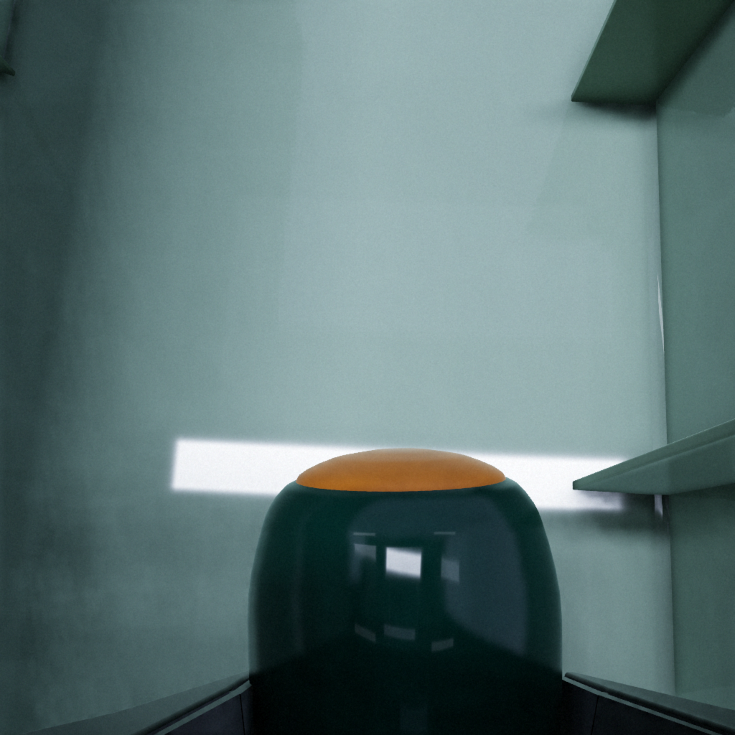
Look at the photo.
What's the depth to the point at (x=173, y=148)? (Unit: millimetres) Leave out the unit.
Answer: 214
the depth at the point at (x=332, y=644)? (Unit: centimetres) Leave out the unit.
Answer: 7.2
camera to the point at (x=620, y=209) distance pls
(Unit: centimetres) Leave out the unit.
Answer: 20.8
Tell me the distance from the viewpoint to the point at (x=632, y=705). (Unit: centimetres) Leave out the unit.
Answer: 6.6
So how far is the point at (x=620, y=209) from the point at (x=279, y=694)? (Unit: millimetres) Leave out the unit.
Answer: 168
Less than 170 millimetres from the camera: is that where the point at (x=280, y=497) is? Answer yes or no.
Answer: Yes.
